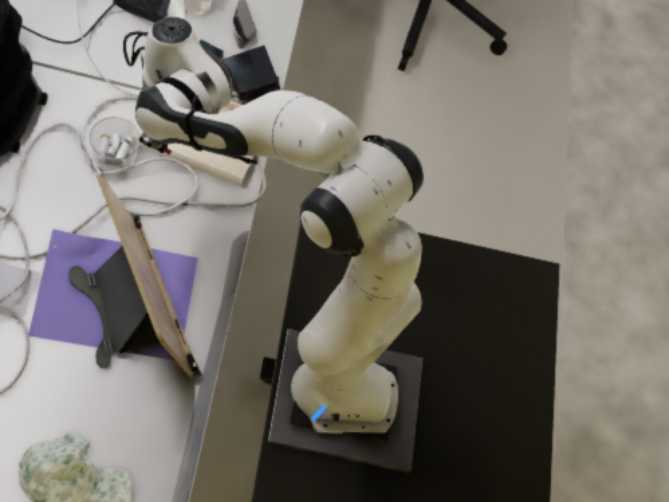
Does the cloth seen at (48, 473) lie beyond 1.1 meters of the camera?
yes

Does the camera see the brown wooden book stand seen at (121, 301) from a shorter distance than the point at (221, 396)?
yes

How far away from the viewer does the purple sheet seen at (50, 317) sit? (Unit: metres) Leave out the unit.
2.29

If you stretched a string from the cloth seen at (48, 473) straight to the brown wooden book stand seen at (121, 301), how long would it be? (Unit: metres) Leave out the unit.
0.39

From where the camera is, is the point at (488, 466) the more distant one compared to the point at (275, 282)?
no

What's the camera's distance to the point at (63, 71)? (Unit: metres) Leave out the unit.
2.61

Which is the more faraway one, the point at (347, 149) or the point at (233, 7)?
point at (233, 7)

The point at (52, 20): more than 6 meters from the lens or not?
no

